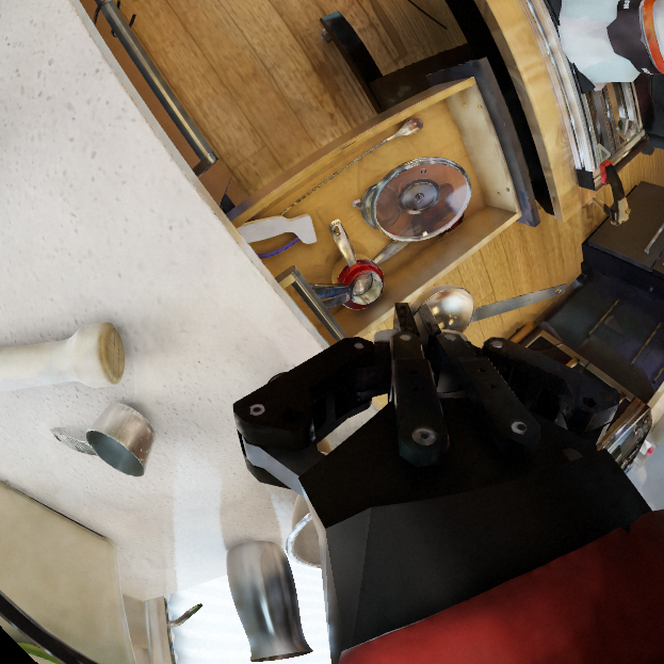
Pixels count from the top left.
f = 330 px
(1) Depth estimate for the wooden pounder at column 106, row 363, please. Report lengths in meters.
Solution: roughly 0.167m
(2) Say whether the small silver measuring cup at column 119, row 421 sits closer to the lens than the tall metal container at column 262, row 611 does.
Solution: yes
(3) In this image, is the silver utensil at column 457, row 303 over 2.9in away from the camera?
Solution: yes
